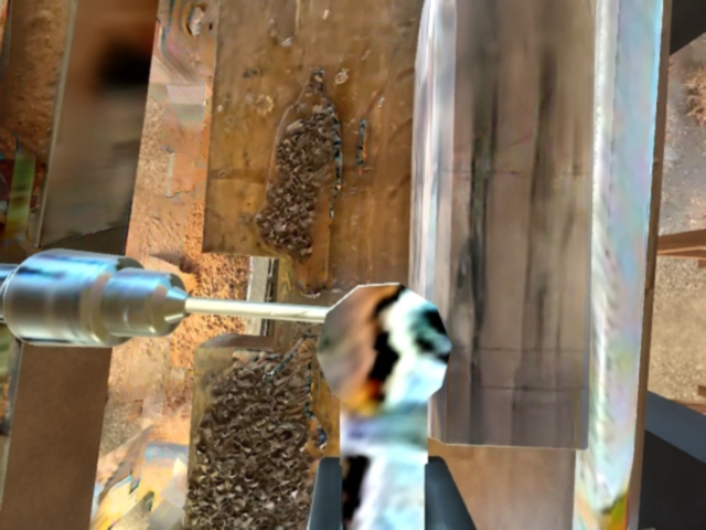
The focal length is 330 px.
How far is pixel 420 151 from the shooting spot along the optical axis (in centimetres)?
16.7

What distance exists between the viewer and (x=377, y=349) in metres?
0.08

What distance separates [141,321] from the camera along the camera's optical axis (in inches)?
6.60

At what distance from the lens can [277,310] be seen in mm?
181

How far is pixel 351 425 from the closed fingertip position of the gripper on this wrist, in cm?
2.3

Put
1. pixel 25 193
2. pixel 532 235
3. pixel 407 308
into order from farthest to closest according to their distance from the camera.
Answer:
1. pixel 25 193
2. pixel 532 235
3. pixel 407 308

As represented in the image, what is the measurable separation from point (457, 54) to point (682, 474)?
15.98 inches

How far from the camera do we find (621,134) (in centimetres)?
17.5

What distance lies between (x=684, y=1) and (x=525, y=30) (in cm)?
42.6

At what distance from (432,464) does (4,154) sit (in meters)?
0.30

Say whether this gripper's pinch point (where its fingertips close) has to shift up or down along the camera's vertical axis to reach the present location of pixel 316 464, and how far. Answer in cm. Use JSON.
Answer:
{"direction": "down", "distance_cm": 6.2}

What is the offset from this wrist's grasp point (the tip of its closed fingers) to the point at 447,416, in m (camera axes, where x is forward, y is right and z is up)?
(0.046, 0.031, -0.001)

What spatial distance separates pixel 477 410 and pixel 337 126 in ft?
0.56

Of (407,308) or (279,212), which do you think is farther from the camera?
(279,212)

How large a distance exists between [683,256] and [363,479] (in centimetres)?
104.7

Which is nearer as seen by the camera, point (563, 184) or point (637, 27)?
point (563, 184)

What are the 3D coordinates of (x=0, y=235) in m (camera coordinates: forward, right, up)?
(0.206, -0.223, 0.018)

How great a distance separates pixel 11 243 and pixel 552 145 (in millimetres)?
314

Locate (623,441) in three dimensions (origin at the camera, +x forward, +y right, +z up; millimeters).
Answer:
(172, 143, -93)

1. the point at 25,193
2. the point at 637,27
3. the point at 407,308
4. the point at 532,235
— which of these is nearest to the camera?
the point at 407,308

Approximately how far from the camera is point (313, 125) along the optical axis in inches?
7.91

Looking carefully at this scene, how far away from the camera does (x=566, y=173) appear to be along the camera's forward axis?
0.440 ft

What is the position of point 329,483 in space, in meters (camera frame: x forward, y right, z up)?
(0.075, -0.005, -0.050)

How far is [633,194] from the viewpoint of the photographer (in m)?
0.17

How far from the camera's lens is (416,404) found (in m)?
0.08

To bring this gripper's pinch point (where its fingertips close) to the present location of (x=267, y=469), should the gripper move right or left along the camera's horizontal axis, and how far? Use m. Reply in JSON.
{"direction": "left", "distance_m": 0.059}
